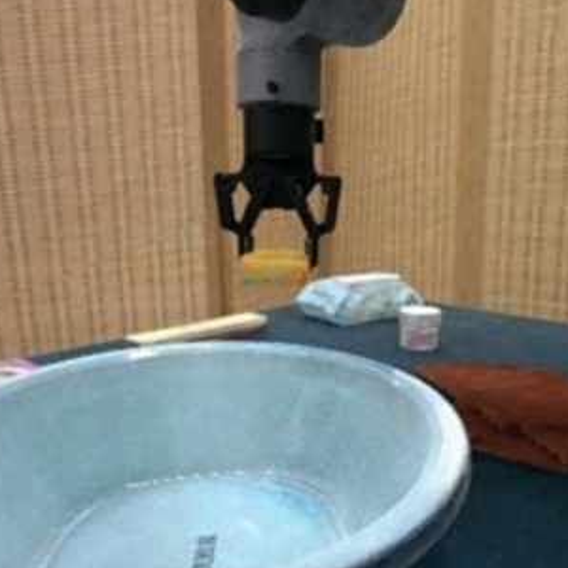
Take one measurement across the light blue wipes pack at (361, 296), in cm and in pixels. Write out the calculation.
True span ≈ 18.7 cm
Edge pixels: (301, 307), (410, 289)
Span in the image = √((410 - 301)² + (307 - 289)²) = 110 px
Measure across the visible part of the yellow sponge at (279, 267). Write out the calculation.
True span ≈ 6.9 cm
Edge pixels: (240, 267), (308, 267)
Span in the image = 308 - 240 = 68 px
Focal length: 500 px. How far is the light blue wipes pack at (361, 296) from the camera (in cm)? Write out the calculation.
Depth = focal length × true span / span in the image = 500 × 18.7 / 110 = 85.0 cm
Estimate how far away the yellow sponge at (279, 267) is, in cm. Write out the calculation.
Depth = focal length × true span / span in the image = 500 × 6.9 / 68 = 50.7 cm
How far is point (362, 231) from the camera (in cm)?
144.6
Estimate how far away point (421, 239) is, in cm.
131.8
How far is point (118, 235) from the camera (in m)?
1.05
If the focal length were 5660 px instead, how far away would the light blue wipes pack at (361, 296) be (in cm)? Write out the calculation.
Depth = focal length × true span / span in the image = 5660 × 18.7 / 110 = 962.2 cm
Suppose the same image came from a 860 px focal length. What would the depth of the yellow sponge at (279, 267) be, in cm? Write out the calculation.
Depth = focal length × true span / span in the image = 860 × 6.9 / 68 = 87.3 cm
